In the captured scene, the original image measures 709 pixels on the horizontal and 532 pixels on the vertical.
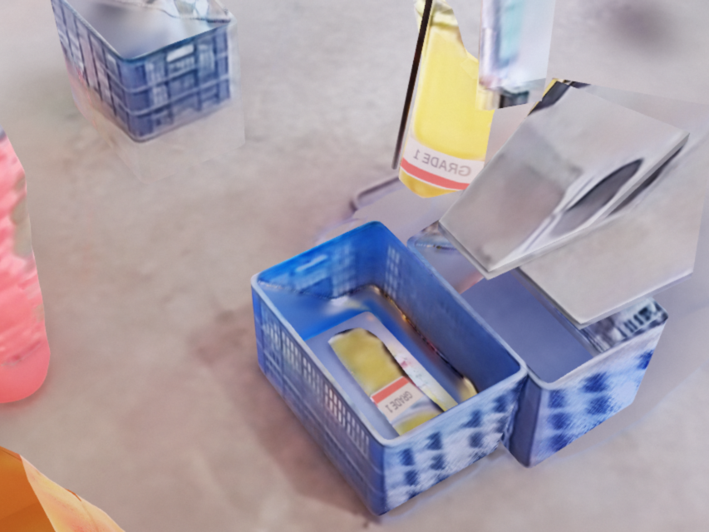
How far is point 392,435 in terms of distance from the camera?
2.416 m

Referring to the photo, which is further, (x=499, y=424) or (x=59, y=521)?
(x=499, y=424)

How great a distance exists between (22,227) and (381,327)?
32.98 inches

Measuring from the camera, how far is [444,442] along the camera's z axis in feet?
7.220

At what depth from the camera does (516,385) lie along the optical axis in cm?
220.2

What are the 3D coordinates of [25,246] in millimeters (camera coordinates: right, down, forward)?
(-665, -39, 2294)

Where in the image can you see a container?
(410, 404)

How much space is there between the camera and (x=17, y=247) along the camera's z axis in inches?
89.04

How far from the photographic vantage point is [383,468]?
213.2cm

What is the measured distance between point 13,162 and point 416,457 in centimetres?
97.5

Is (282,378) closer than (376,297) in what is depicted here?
Yes

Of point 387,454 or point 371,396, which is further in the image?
point 371,396

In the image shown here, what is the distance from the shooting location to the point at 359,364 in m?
2.509

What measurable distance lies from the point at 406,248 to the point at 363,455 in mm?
473

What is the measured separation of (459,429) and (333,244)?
1.623ft

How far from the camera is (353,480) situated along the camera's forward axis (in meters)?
2.301

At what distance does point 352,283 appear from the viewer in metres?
2.555

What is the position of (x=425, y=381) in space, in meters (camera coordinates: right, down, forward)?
(0.158, 0.257, 2.518)
